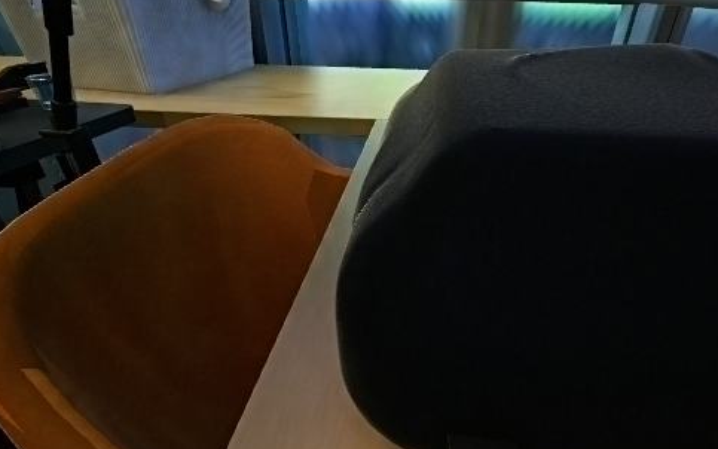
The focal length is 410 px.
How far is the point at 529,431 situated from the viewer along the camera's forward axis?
0.427ft

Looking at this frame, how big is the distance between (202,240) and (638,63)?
447mm

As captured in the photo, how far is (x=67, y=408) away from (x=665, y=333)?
1.016ft

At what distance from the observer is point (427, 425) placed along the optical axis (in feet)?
0.45

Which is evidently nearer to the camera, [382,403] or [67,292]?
[382,403]

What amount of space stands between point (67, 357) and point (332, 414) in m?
0.23

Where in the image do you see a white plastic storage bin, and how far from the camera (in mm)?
(112, 34), 766 mm

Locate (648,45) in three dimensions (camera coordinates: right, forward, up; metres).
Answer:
(0.185, 0.261, 0.111)

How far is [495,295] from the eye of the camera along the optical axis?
12.0cm

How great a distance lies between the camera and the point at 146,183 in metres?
0.44

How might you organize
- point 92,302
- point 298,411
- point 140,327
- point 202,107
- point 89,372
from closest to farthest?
point 298,411 → point 89,372 → point 92,302 → point 140,327 → point 202,107

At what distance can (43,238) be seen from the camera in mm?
335

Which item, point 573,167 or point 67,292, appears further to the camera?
point 67,292

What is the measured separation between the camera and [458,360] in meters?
0.12

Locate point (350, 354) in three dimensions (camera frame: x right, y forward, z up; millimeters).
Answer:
(-3, 151, -50)

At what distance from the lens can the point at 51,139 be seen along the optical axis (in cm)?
51.6

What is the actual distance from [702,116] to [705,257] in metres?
0.06

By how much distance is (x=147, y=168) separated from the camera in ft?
1.46
